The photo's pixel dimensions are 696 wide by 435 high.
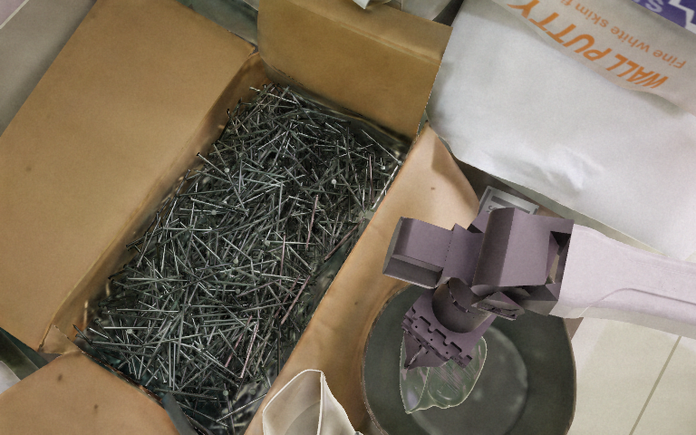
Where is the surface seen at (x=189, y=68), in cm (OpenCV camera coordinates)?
(-20.7, -19.5, 77.2)

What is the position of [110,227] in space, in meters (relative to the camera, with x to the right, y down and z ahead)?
(-0.288, 0.013, 0.712)

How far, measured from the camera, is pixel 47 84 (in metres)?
0.77

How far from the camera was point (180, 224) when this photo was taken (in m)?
0.76

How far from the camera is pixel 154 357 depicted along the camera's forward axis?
0.70 metres

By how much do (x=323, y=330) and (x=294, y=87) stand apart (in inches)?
12.90

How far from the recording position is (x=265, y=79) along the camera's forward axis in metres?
0.83

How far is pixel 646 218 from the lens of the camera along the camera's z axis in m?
0.73

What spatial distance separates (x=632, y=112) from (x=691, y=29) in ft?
0.61

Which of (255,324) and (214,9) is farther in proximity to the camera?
(214,9)

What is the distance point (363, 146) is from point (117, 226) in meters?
0.33

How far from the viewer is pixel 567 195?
739 millimetres

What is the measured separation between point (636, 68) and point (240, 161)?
47.6cm

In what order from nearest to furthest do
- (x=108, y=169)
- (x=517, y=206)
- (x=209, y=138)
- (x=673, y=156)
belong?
1. (x=673, y=156)
2. (x=108, y=169)
3. (x=209, y=138)
4. (x=517, y=206)

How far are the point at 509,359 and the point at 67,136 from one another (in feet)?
2.12

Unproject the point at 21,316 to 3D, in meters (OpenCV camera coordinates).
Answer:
(-0.379, 0.115, 0.682)

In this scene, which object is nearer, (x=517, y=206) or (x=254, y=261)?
(x=254, y=261)

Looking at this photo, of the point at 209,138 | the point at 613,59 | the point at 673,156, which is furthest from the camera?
the point at 209,138

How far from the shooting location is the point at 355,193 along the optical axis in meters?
0.80

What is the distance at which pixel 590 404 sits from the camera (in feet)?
2.74

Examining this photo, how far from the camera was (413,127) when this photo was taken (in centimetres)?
71.1

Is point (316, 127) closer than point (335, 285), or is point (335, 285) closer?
point (335, 285)

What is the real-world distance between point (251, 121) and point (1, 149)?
318mm
